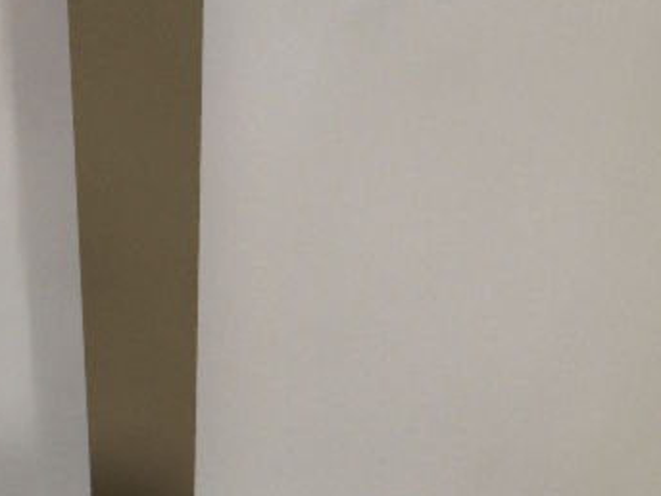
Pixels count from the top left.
Question: If I'm looking through this camera, how far away is the brown thin wooden strip at <116, 52>?
a. 2 inches
b. 3 inches
c. 13 inches
d. 6 inches
Answer: b

Question: What's the distance to the surface at <356, 485> from the camera position?
a. 5 inches
b. 2 inches
Answer: a

Question: How far off is the surface at <112, 314> from whoever took this picture?
a. 13 inches
b. 6 inches
c. 9 inches
d. 4 inches
Answer: d

Question: Depth reading at the surface at <187, 423>?
a. 2 inches
b. 4 inches
Answer: b

